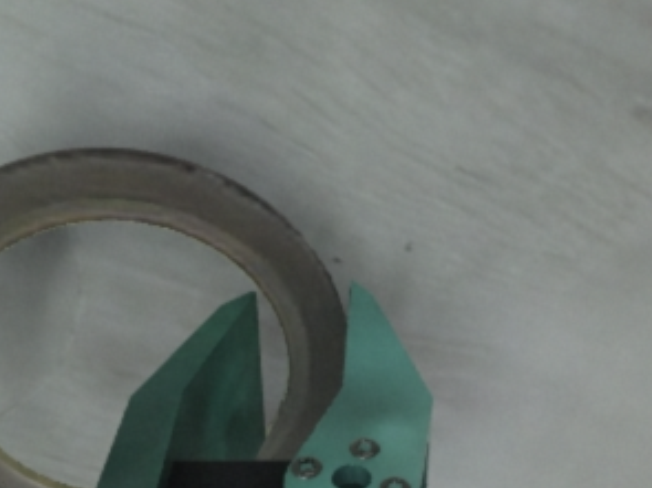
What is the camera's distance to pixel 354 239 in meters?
0.200

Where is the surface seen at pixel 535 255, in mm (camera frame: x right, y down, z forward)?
(55, 3, 204)

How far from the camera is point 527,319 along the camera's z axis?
21.2cm

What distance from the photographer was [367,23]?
0.584ft

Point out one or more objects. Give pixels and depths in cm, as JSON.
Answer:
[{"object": "grey ring", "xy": [107, 193], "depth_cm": 15.9}]

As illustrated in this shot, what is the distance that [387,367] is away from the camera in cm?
14.1

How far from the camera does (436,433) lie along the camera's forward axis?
8.94 inches

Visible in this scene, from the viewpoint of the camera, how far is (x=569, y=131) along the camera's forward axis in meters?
0.190

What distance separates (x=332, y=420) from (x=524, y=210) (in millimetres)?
94

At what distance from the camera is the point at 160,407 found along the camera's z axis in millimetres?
135

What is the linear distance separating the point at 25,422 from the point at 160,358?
4.4 cm

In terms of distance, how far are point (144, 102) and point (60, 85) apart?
19mm

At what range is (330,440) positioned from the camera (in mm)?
123

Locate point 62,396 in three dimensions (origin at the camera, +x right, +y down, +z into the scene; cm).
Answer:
(-7.2, 4.2, 21.7)
